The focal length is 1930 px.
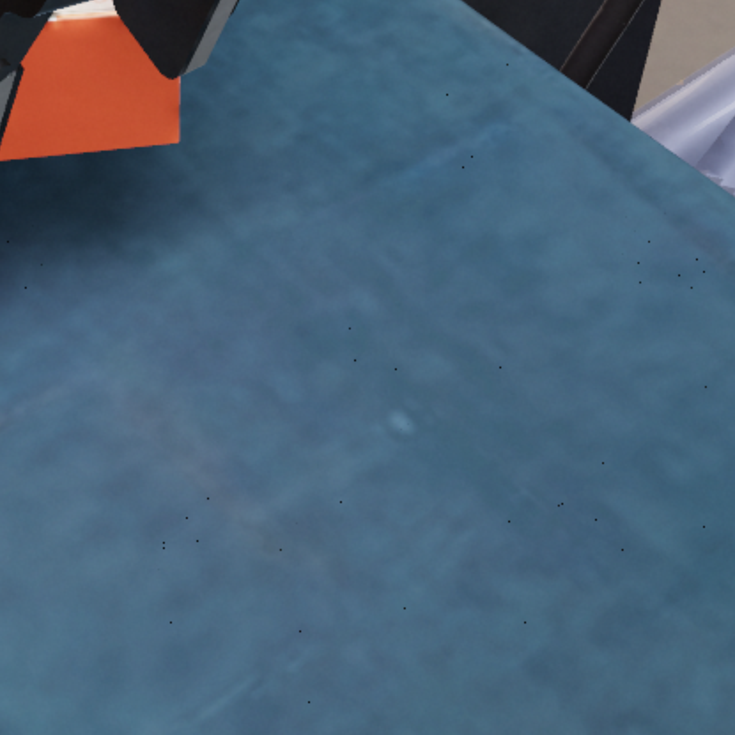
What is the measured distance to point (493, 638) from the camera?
55.2 cm

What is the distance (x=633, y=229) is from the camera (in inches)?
25.86

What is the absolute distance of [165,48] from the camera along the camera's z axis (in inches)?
13.72

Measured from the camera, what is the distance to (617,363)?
24.37 inches

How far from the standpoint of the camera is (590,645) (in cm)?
55.4

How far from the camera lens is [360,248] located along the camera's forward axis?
64.0cm

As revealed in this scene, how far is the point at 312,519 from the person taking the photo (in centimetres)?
57.1

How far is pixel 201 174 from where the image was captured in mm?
656

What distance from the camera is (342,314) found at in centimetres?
62.2
